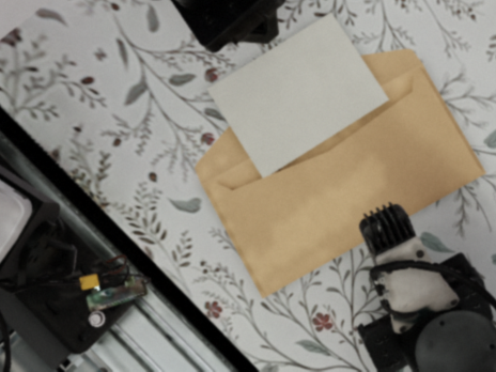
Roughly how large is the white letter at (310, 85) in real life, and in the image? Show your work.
Actual span ≈ 12.9 cm
Endpoints: (235, 133), (360, 55)
Span in the image = √((360 − 235)² + (133 − 55)²) = 147 px
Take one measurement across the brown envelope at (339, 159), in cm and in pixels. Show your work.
Actual span ≈ 21.8 cm
Endpoints: (223, 225), (443, 101)
Span in the image = √((443 − 223)² + (225 − 101)²) = 253 px
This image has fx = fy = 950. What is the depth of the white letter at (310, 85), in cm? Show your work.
Depth = focal length × actual span ÷ span in the image = 950 × 12.9 ÷ 147 = 83.4 cm
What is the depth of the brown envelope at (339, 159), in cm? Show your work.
Depth = focal length × actual span ÷ span in the image = 950 × 21.8 ÷ 253 = 81.9 cm
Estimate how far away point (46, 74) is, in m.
0.84
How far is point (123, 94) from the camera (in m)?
0.83
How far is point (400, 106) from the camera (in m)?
0.83
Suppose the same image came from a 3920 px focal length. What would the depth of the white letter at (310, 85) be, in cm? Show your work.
Depth = focal length × actual span ÷ span in the image = 3920 × 12.9 ÷ 147 = 344.0 cm
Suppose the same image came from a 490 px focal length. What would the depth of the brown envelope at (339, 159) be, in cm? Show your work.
Depth = focal length × actual span ÷ span in the image = 490 × 21.8 ÷ 253 = 42.2 cm
